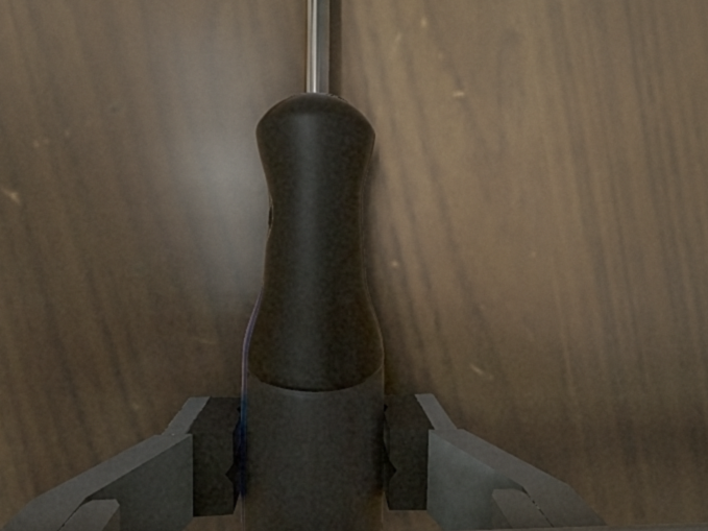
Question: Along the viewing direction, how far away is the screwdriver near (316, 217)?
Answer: It's about 6 cm away.

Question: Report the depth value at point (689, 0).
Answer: That's 10 cm.

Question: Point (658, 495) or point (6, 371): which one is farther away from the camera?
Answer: The farther one is point (658, 495).

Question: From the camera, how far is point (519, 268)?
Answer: It's 10 cm away.

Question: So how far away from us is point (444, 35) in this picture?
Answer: Depth: 9 cm.

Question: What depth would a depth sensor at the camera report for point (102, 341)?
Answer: It's 9 cm away.

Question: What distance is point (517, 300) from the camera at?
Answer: The camera is 10 cm from point (517, 300).

